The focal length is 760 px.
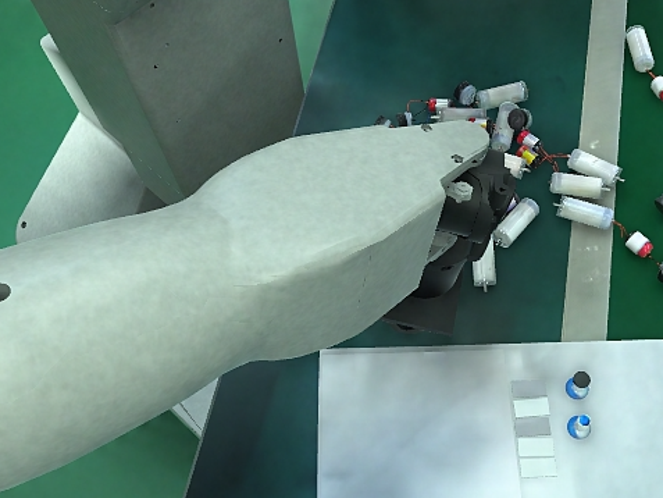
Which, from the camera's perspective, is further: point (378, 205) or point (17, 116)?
point (17, 116)

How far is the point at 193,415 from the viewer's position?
3.887 ft

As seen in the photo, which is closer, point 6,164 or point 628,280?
point 628,280

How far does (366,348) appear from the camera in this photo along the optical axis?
2.233 feet

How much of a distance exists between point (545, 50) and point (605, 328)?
33.5 centimetres

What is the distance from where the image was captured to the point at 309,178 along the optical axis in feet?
1.35

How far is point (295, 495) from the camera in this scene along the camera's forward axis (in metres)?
0.63

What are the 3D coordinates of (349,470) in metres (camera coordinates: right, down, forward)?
(0.015, 0.184, 0.630)

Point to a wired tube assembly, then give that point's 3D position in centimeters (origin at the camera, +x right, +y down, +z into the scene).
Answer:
[638,46], at (33.5, -22.1, 80.2)

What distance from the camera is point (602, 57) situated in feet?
2.69

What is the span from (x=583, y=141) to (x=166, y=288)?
21.56 inches

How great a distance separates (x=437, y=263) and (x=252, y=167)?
0.17 meters

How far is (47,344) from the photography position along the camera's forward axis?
331 mm

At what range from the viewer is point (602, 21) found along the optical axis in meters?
0.84

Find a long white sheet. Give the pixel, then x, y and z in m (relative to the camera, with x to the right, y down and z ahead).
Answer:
(642,422), at (0.266, 0.148, 0.626)

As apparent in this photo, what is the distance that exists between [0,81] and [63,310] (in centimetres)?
172.3

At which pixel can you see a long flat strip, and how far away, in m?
(603, 24), 0.842 m

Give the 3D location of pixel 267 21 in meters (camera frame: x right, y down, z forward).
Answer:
(-0.062, -0.222, 0.752)

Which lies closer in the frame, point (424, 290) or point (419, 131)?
point (419, 131)

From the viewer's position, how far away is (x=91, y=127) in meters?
1.17
